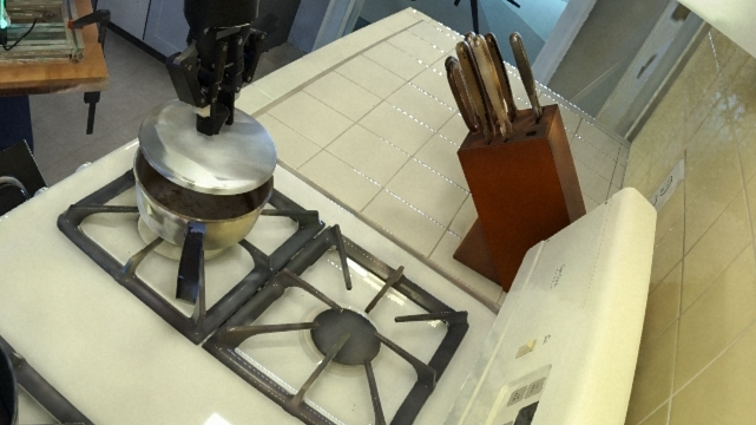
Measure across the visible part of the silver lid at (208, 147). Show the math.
Actual size ≈ 15.6 cm
Edges: (139, 142), (277, 153)
Size in the image = √((277 - 139)² + (153 - 142)²) = 138 px
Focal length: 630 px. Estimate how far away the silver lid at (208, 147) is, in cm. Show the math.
Distance = focal length × actual size / size in the image = 630 × 15.6 / 138 = 71.2 cm
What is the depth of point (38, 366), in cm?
53.2
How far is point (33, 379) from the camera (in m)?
0.512
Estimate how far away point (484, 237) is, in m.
0.807
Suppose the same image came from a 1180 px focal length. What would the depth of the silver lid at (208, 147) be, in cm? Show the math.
Distance = focal length × actual size / size in the image = 1180 × 15.6 / 138 = 133.4 cm
